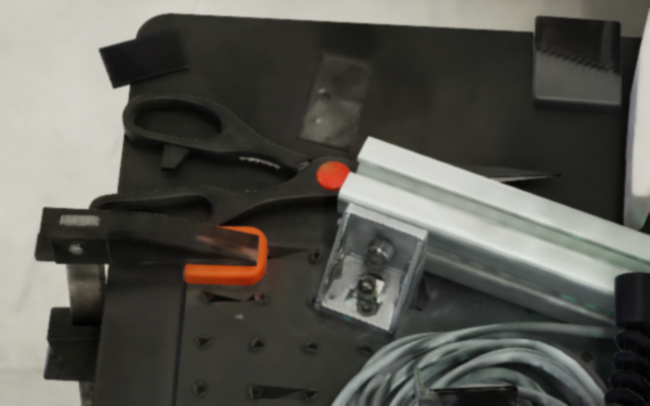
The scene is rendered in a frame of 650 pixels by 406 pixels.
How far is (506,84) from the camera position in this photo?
1.236 m

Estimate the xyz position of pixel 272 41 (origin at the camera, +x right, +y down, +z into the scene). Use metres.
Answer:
(-0.027, -0.083, 1.249)

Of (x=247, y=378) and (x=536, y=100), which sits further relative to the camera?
(x=536, y=100)

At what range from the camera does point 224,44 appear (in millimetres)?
1247

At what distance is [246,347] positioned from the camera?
1.132m

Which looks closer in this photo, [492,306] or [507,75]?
[492,306]

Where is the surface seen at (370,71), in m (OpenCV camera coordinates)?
(0.023, -0.067, 1.238)

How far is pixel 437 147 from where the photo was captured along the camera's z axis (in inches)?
47.76

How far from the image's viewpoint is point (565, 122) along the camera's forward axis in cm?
122.3

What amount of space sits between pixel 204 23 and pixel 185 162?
8.8 centimetres

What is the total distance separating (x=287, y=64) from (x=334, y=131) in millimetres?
49

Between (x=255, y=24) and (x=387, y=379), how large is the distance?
23.2 cm

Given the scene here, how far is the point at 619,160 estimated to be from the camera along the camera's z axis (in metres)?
1.211

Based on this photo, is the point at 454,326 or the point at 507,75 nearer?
the point at 454,326

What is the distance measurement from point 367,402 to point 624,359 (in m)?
0.118

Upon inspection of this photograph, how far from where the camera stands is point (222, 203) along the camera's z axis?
1179 mm

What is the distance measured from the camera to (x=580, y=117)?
122.5 cm
